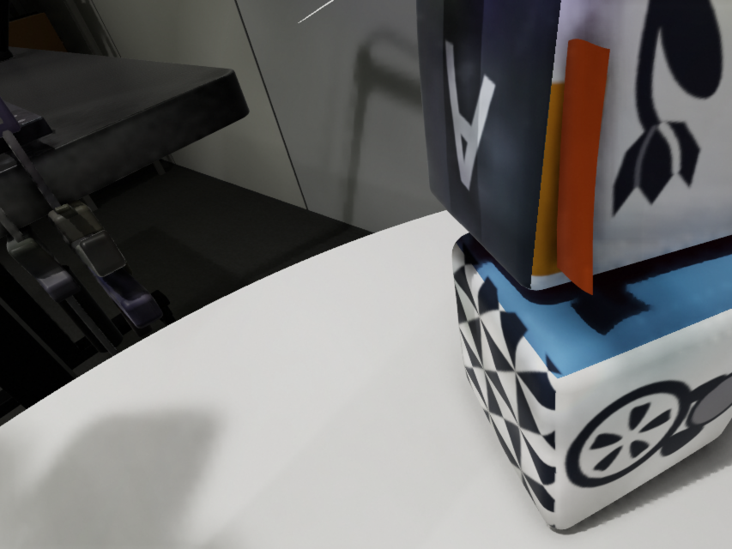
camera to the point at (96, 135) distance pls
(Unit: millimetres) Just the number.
339
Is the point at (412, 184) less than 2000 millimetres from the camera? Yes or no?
yes
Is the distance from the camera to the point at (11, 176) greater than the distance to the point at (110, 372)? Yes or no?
yes
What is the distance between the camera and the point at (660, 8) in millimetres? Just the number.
80
